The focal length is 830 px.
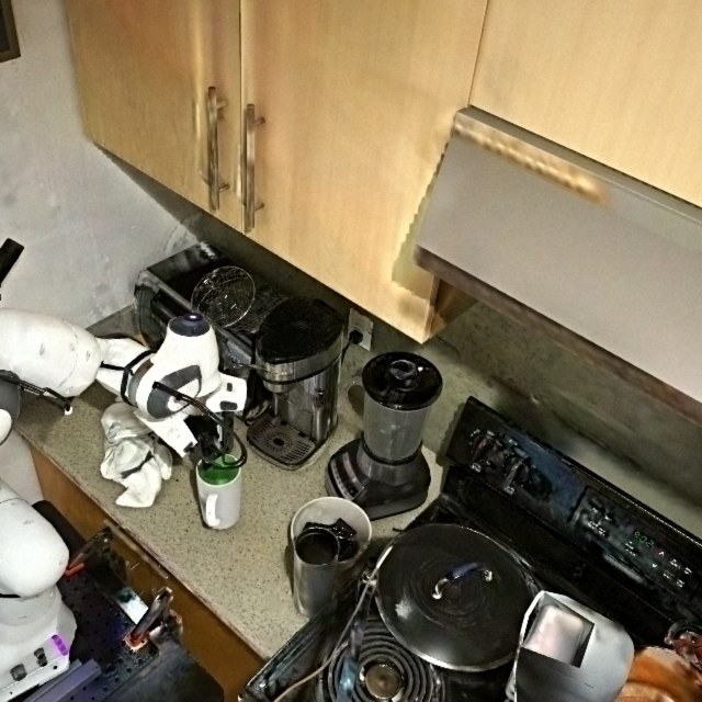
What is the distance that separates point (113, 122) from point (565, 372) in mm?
962

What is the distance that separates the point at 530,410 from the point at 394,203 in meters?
0.624

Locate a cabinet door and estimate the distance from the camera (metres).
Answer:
[151, 119], 1.471 metres

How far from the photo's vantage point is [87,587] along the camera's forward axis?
1.625 meters

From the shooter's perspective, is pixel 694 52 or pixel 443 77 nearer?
pixel 694 52

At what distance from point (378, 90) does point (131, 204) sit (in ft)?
3.061

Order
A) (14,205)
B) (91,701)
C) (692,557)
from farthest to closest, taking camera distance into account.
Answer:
(14,205), (91,701), (692,557)

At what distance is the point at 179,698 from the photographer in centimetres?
149.7

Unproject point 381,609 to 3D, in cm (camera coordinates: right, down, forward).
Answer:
(5.5, 46.9, 150.4)

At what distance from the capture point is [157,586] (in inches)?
72.82

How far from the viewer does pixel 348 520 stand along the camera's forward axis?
1.683 metres

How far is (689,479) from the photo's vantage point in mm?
1440

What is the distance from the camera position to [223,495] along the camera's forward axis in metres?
1.579

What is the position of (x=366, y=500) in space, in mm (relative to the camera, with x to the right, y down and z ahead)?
(32, 304, 1682)

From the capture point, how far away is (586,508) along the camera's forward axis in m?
1.461

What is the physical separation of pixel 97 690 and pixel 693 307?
1.208 meters

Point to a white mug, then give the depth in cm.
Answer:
(213, 496), 156.0 cm

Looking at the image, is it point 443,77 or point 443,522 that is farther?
point 443,522

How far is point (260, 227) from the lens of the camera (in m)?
1.411

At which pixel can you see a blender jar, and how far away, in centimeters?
(387, 429), 157.9 centimeters
